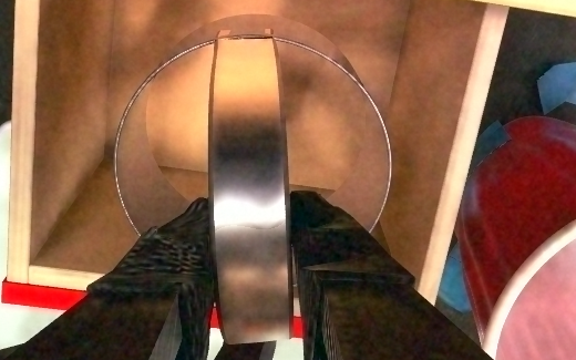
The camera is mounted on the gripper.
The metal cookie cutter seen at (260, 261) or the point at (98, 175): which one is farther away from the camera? The point at (98, 175)
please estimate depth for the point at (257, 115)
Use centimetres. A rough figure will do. 10 cm
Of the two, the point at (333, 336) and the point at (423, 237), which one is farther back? The point at (423, 237)
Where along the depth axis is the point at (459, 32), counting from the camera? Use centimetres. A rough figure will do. 18 cm
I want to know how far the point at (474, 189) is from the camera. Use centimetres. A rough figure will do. 24 cm
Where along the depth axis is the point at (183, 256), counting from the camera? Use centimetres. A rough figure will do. 10 cm
